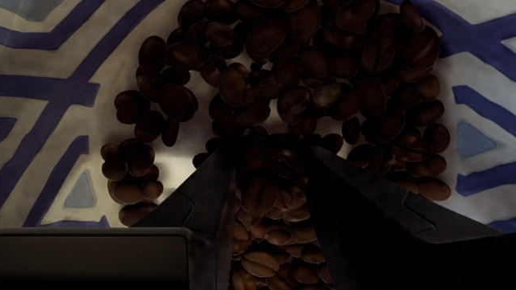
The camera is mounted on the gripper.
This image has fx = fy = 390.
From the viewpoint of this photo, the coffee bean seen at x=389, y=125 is 10.5 cm away.
